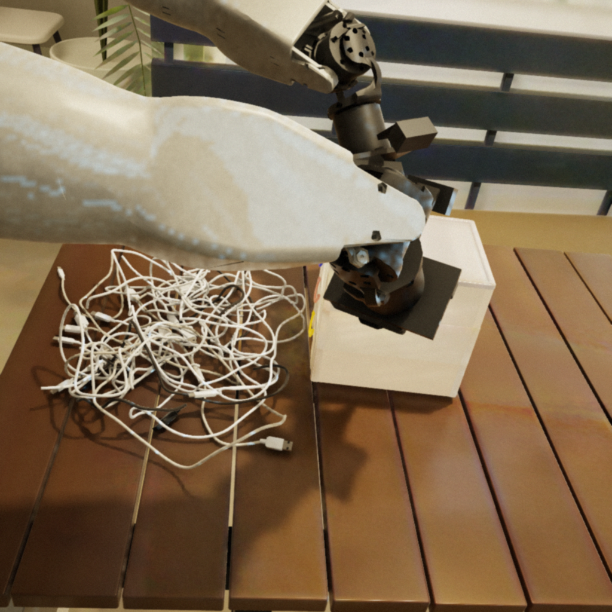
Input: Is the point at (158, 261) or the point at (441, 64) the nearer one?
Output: the point at (158, 261)
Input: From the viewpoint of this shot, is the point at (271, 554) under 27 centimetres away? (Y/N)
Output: N
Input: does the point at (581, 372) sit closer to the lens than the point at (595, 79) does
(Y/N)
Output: Y
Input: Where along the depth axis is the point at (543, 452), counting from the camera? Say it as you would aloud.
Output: sixty-nine centimetres
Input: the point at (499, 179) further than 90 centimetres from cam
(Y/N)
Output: Y
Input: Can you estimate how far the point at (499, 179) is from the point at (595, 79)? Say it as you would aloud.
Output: thirty-four centimetres
